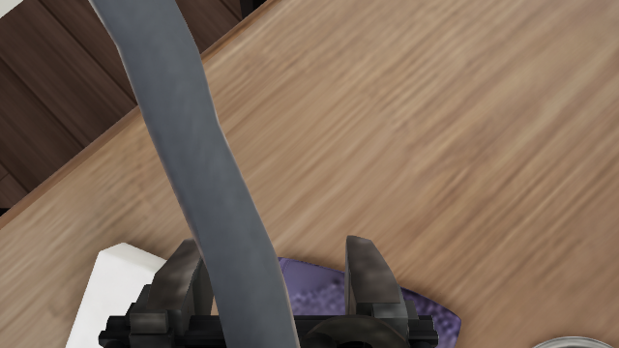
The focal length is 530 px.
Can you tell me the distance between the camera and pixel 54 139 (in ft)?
3.064

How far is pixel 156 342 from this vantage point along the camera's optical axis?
150 mm

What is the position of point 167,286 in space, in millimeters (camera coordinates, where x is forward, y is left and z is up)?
(161, 43, -34)

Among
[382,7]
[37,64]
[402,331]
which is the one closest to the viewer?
[402,331]

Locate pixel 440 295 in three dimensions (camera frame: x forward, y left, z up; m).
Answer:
(0.279, -0.069, -0.064)

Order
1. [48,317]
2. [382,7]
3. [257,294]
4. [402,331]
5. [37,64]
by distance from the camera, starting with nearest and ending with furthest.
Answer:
[257,294] < [402,331] < [48,317] < [382,7] < [37,64]

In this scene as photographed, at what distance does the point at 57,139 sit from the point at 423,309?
84.3cm

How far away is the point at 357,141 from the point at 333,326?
15.2 centimetres

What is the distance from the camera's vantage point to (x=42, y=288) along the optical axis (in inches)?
10.44

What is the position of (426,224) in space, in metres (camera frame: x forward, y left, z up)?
(0.281, -0.062, -0.027)

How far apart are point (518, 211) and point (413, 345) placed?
15.8 cm

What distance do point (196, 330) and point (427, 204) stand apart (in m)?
0.159

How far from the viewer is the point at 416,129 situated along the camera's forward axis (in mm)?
284

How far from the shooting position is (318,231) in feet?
0.908

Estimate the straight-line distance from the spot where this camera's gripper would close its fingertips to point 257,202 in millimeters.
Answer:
78

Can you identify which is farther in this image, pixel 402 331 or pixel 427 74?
pixel 427 74

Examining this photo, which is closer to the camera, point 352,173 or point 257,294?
point 257,294

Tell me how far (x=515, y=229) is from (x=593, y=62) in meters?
0.103

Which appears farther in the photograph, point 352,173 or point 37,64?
point 37,64

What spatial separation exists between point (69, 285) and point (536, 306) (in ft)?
0.794

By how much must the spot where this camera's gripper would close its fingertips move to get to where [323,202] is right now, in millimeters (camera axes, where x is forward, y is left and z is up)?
(77, -19, 17)

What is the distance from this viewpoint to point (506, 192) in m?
0.285

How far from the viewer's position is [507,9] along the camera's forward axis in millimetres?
292

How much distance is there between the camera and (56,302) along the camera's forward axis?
10.45 inches

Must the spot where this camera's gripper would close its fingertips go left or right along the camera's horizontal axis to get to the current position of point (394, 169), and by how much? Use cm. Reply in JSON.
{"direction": "right", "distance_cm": 5.7}

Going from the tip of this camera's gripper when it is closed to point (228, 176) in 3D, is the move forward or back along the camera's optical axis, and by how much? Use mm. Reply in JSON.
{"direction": "back", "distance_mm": 157}

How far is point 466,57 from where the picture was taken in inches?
11.36
